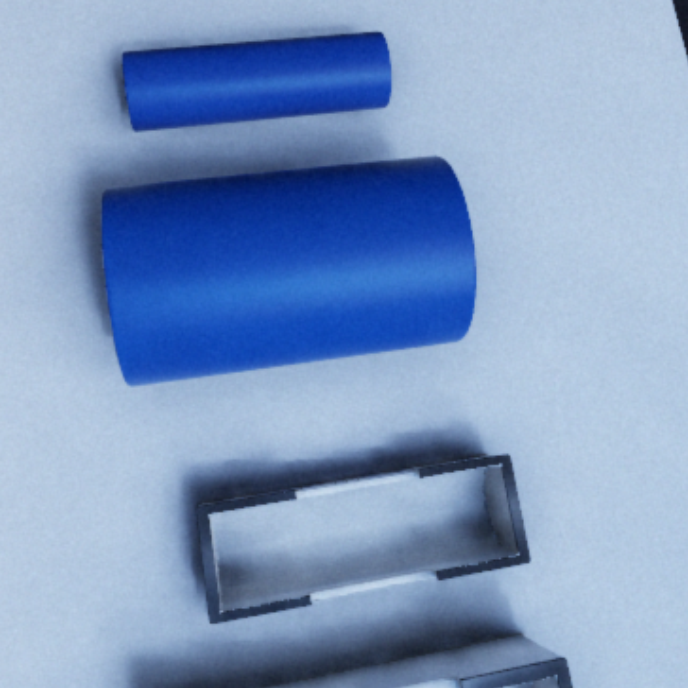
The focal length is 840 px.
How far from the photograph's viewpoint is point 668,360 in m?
0.170

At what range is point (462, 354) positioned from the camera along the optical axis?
164 millimetres

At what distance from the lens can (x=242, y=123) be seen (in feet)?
0.541

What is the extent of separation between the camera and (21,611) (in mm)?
147

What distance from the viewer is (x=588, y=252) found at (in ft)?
0.560

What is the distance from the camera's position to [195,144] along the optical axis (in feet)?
0.534

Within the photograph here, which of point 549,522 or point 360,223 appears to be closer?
point 360,223

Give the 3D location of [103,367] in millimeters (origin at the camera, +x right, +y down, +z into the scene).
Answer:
(-44, 4, 154)

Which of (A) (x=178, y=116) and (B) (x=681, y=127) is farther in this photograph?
(B) (x=681, y=127)

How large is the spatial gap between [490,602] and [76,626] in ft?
0.239

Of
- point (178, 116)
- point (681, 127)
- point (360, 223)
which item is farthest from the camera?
point (681, 127)

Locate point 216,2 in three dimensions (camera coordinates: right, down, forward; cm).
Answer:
(-2.6, -7.0, 16.8)

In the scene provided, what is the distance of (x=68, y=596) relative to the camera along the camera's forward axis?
148 millimetres

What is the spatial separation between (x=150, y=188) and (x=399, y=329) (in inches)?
1.82

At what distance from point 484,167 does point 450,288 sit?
0.155 feet

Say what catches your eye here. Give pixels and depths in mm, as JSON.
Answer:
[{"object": "large blue cylinder", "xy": [218, 258], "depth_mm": 126}, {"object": "thin blue rod", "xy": [244, 86], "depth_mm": 151}]

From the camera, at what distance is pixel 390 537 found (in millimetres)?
157

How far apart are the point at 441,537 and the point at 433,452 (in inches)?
0.60
